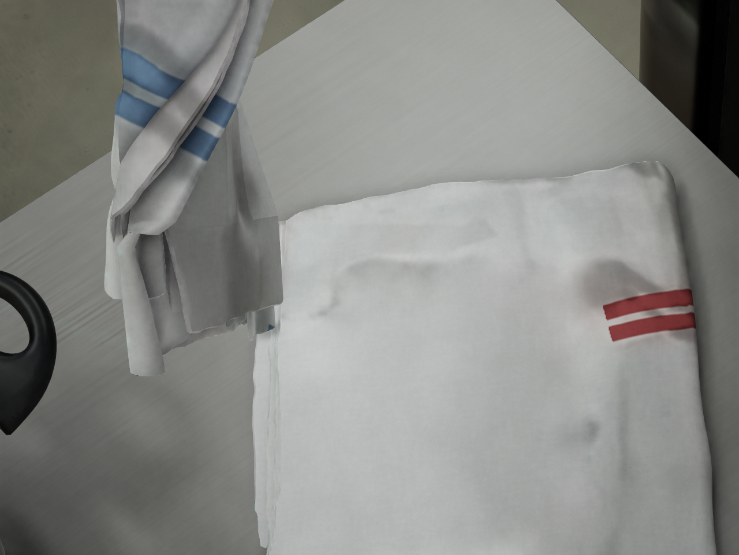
How much distance lies between the white towel seen at (205, 178) and the black pot seen at (25, 387), point to point, in metres? Just the number. 0.203
How far is the spot at pixel (704, 188) away from the spot at pixel (515, 134), in metres? Just the number. 0.103
Which one is less deep in the scene, the spot at pixel (503, 385) or the white towel seen at (205, 178)? white towel seen at (205, 178)
I want to know how far the black pot seen at (25, 387) is from the camera. (in metres) Just the number. 0.961
Range to the spot at pixel (116, 404), in metres? Just the number. 1.071
What's the straight distance from the spot at pixel (661, 462) over to the spot at pixel (309, 163), in metres? Just the number. 0.254
What distance separates the spot at pixel (116, 404) from the spot at pixel (503, 385), in metres? Just the number. 0.193
Can you tell if the spot at pixel (515, 134) is more than 1.9 metres away from the camera? True or false? False.
